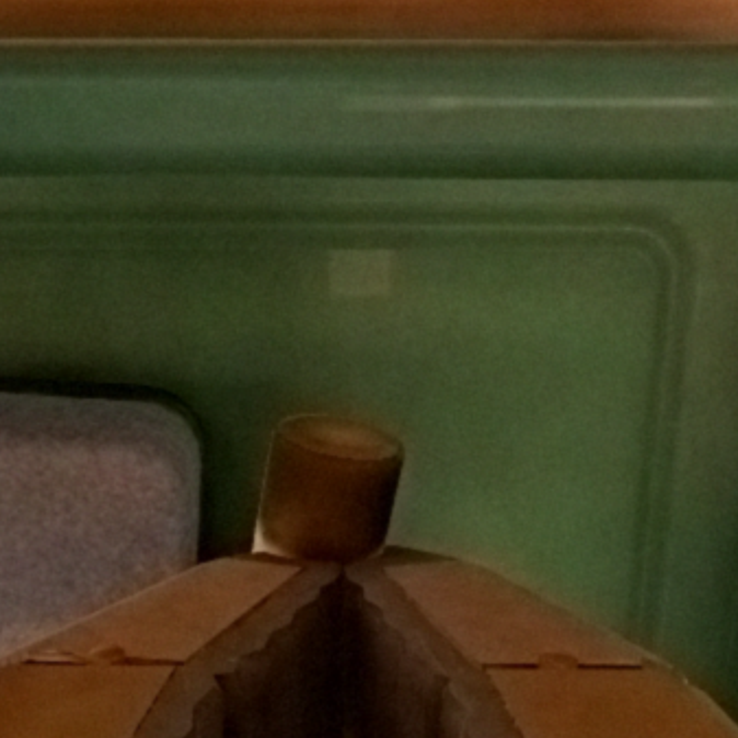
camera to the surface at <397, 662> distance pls 9.8 centimetres
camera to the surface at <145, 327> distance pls 20.3 centimetres
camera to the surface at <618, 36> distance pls 19.1 centimetres
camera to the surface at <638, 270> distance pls 20.1 centimetres
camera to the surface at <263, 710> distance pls 9.4 centimetres
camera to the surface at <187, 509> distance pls 18.9 centimetres
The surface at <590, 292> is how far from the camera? 20.2 centimetres
